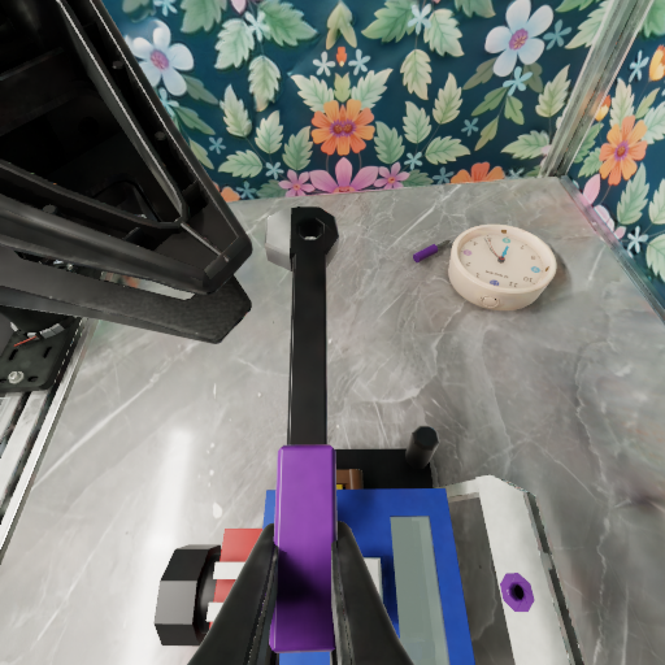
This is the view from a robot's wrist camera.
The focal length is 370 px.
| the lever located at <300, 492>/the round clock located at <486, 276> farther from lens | The round clock. |
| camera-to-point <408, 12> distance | 49.6 centimetres. |
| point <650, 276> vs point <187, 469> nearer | Point <187, 469>. |
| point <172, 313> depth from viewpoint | 9.4 centimetres. |
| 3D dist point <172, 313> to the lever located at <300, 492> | 5.5 centimetres. |
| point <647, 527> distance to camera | 31.6 centimetres. |
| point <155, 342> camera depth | 45.9 centimetres. |
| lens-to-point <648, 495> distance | 33.0 centimetres. |
